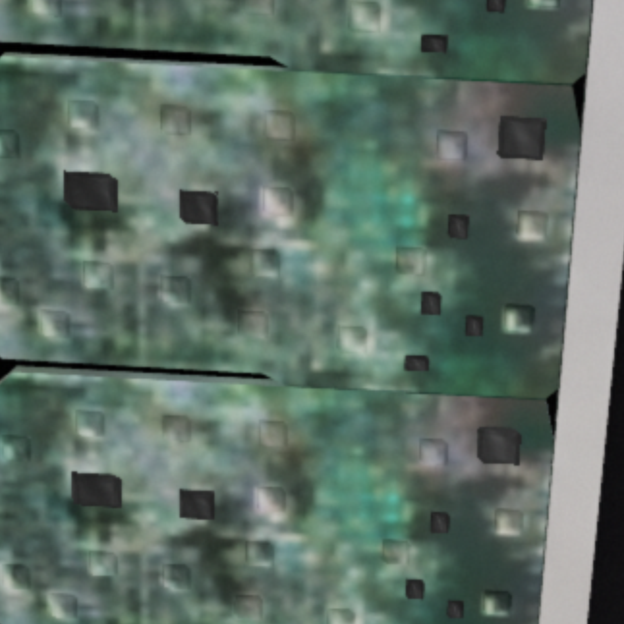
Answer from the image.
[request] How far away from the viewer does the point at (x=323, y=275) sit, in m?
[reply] approx. 0.137 m
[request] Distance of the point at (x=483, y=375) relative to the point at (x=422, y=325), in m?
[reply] approx. 0.008 m
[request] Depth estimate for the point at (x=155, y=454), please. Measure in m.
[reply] approx. 0.146 m
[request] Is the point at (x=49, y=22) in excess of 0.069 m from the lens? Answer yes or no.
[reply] yes
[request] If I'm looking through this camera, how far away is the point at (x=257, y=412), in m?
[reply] approx. 0.143 m
